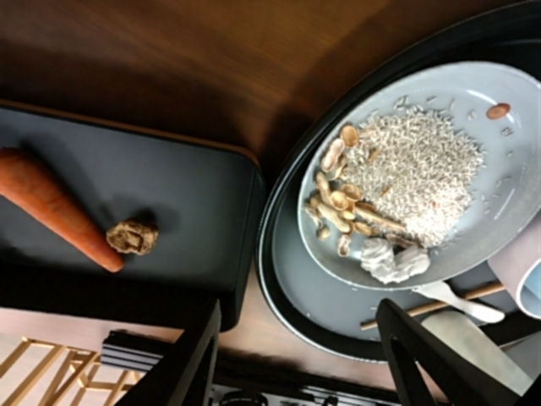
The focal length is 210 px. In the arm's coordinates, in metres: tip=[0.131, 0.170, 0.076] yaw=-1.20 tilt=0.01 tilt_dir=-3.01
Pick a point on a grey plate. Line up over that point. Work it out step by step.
Grey plate: pixel (461, 94)
Where the gripper would land: (284, 207)
Offset right in the image: about 0.116 m
Offset up in the image: about 0.090 m
Image right, in the arm's axes = (cos(yaw), sin(yaw)) = (cos(-1.20), sin(-1.20)) = (0.362, -0.932)
Image up, in the arm's axes = (-sin(yaw), cos(yaw)) = (0.932, 0.362)
Move = offset right * image right + offset up * image up = 0.116 * (0.362, -0.932) + 0.090 * (0.932, 0.362) = (0.126, -0.076) m
New position = tip + move = (0.131, 0.170) + (0.126, -0.076) = (0.257, 0.094) m
Length of the move = sqrt(0.126^2 + (-0.076)^2) = 0.147 m
Lined up to begin with (within 0.02 m)? 0.147 >= 0.02, so no
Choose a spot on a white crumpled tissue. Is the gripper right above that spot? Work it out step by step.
White crumpled tissue: pixel (380, 263)
Where the gripper would land: (284, 207)
Offset right in the image: about 0.086 m
Offset up in the image: about -0.043 m
Image right, in the arm's axes = (cos(yaw), sin(yaw)) = (cos(-1.20), sin(-1.20)) = (0.362, -0.932)
Image up, in the arm's axes = (-sin(yaw), cos(yaw)) = (0.932, 0.362)
Move = offset right * image right + offset up * image up = 0.086 * (0.362, -0.932) + (-0.043) * (0.932, 0.362) = (-0.009, -0.096) m
New position = tip + move = (0.131, 0.170) + (-0.009, -0.096) = (0.122, 0.074) m
Length of the move = sqrt((-0.009)^2 + (-0.096)^2) = 0.096 m
Lined up (within 0.02 m)? 0.096 >= 0.02, so no
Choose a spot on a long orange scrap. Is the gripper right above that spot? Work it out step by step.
Long orange scrap: pixel (23, 172)
Where the gripper would land: (284, 207)
Offset right in the image: about -0.188 m
Offset up in the image: about 0.041 m
Image right, in the arm's axes = (cos(yaw), sin(yaw)) = (cos(-1.20), sin(-1.20)) = (0.362, -0.932)
Image up, in the arm's axes = (-sin(yaw), cos(yaw)) = (0.932, 0.362)
Move = offset right * image right + offset up * image up = -0.188 * (0.362, -0.932) + 0.041 * (0.932, 0.362) = (-0.030, 0.190) m
New position = tip + move = (0.131, 0.170) + (-0.030, 0.190) = (0.101, 0.360) m
Length of the move = sqrt((-0.030)^2 + 0.190^2) = 0.192 m
Lined up (within 0.02 m)? 0.192 >= 0.02, so no
